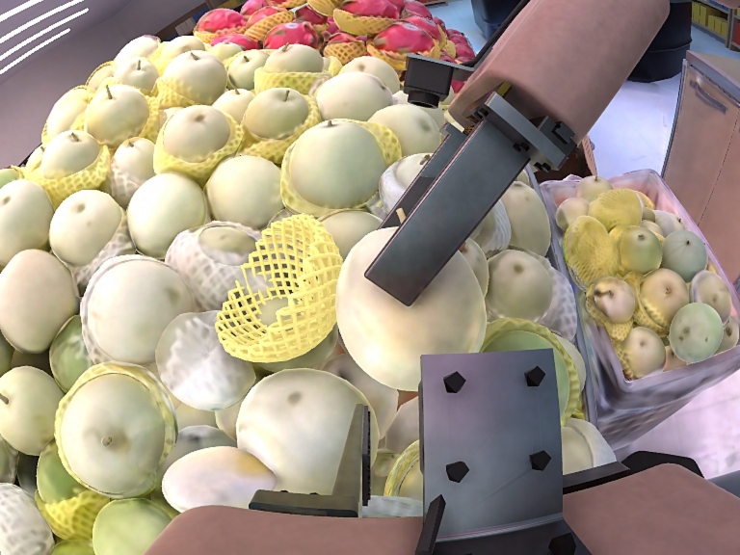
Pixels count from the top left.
Tell me the distance between the surface at column 157, row 350 and the yellow foam net sleeve at column 274, row 344. I need it in millimeters. Leave out the unit. -> 107
In this picture, how far from the camera is the yellow foam net sleeve at column 274, row 344 in millimeters? Leave out the unit. -> 198
Tell which is farther away: the surface at column 736, row 251 or the surface at column 157, row 350. -> surface at column 736, row 251
Looking at this photo, is the surface at column 655, row 457 farther from the camera than the display melon at column 45, row 308? -> Yes.
Need to know the nearer one: the surface at column 349, row 279 or the surface at column 679, row 139. -> surface at column 349, row 279
nearer the camera? the surface at column 200, row 268 or the surface at column 433, row 27 -> surface at column 200, row 268
What is the true 3D distance from the display melon at column 45, row 308 to the surface at column 655, row 457 in millimeters? Leave out the unit. -> 1495
